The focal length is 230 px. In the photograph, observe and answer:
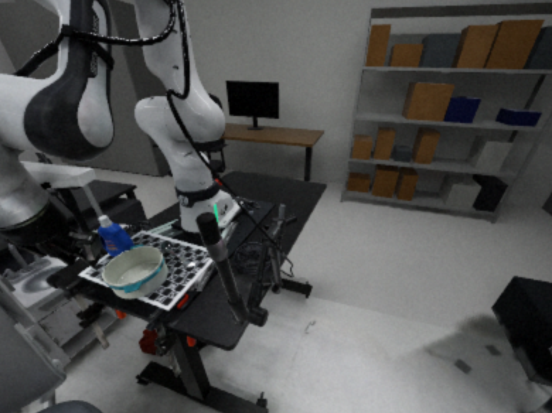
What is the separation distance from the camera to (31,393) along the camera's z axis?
1.939 feet

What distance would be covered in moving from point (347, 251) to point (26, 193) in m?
1.926

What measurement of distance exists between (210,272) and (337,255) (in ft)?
4.785

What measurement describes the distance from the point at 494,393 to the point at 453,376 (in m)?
0.174

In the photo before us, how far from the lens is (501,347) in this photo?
1.166m

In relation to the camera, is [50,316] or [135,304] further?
[50,316]

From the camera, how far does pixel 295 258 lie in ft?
6.246

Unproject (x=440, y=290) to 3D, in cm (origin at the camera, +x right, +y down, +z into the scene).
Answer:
(119.3, 61.9, 153.8)

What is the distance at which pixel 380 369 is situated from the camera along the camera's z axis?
3.639 feet

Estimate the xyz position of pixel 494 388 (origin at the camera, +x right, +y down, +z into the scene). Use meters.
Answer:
(1.081, 0.903, 0.998)

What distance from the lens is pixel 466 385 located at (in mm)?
1018

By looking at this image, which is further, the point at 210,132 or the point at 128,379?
the point at 128,379

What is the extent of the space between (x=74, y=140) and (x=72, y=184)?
13.2 cm

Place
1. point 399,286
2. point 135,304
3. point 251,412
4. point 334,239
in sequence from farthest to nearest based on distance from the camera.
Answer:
point 334,239
point 399,286
point 251,412
point 135,304

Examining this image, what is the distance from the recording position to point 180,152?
709 millimetres

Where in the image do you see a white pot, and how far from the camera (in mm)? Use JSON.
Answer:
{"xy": [142, 280], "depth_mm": 544}

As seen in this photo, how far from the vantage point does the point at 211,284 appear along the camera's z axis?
66.2 cm

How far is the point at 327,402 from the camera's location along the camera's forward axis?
1.004 meters
